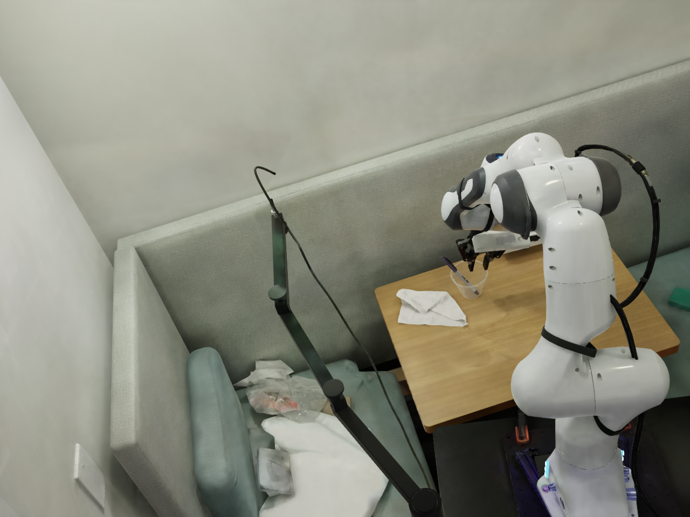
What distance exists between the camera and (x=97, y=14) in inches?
63.65

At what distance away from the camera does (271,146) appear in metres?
1.92

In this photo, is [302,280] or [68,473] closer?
[68,473]

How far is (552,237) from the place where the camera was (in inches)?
46.99

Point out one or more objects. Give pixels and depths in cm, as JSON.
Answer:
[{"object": "white cloth", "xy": [431, 313], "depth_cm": 200.5}, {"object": "clear bag", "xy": [268, 378], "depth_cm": 225.8}, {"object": "grey box", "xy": [268, 465], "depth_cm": 202.3}]

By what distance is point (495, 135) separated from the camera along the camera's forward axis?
78.10 inches

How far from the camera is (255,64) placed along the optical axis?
1.77m

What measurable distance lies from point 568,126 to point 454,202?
599 mm

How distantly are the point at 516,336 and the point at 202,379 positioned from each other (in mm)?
836

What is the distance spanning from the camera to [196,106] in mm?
1807

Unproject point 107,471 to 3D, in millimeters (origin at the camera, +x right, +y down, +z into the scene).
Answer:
(-491, 441, 1550)

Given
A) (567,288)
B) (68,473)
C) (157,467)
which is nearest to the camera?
(567,288)

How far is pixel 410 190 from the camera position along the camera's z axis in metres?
2.04

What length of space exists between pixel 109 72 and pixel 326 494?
1.18 m

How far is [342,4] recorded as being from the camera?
172.5cm

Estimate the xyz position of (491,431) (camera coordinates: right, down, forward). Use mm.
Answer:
(328, 386, 1674)

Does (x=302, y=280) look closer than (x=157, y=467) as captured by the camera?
No

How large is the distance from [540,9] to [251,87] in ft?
2.42
